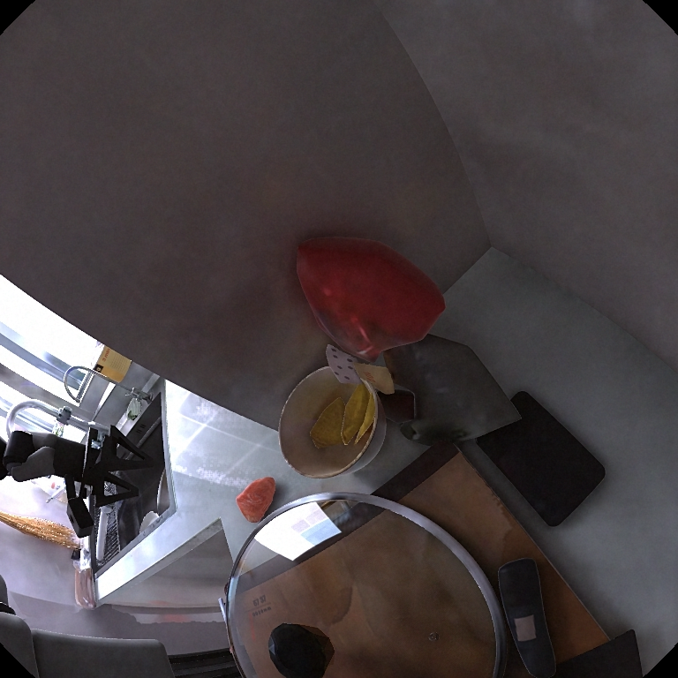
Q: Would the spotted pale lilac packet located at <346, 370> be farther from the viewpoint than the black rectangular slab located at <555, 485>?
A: Yes
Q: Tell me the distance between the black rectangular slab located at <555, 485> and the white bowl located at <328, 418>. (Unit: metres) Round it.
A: Approximately 0.26 m
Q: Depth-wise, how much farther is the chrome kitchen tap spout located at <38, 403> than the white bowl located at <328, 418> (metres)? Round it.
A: Approximately 0.25 m
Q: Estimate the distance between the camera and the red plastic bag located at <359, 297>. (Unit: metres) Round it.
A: Approximately 0.23 m
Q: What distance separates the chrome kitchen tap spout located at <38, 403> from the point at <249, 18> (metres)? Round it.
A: Approximately 1.04 m
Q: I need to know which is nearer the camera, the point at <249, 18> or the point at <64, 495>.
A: The point at <249, 18>
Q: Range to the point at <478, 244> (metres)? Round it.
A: Approximately 0.39 m
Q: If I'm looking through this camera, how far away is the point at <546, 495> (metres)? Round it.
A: Approximately 0.22 m
